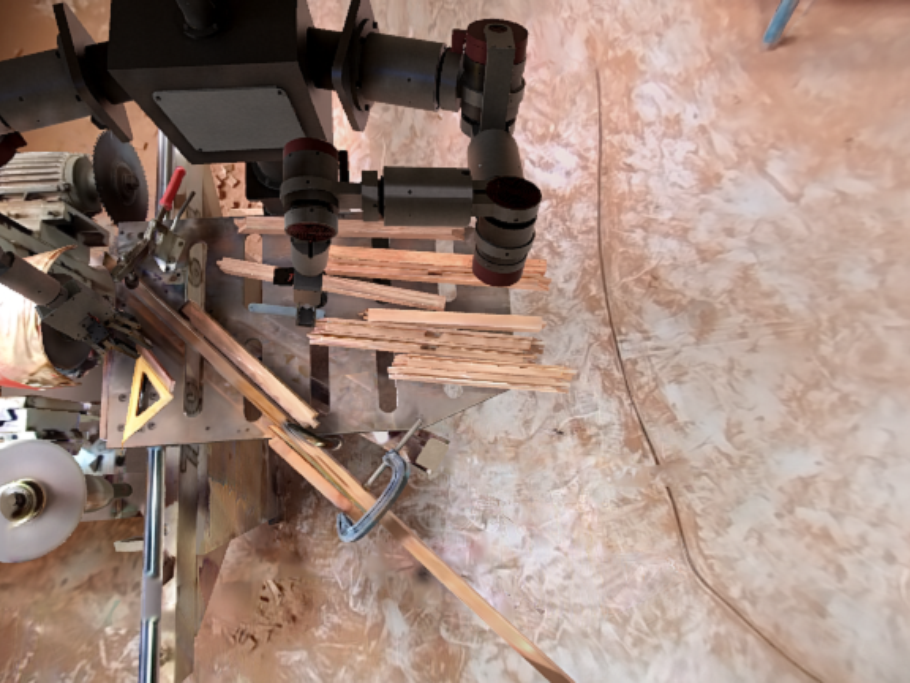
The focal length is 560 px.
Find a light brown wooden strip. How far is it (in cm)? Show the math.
Location: (217, 339)
Edge pixels: (183, 303), (317, 426)
Size in the image = sqrt((317 - 183)**2 + (426 - 303)**2) = 182 px
Physical size ~ 40.8 cm
Depth = focal length * physical size / size in the image = 560 * 40.8 / 182 = 125.5 cm
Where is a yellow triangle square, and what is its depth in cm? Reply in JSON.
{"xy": [157, 369], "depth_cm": 115.0}
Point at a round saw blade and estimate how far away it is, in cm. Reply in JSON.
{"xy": [48, 492], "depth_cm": 116.5}
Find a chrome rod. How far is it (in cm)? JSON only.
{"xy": [150, 623], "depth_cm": 122.4}
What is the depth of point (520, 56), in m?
0.84
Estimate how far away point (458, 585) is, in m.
1.13
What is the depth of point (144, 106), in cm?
90.1
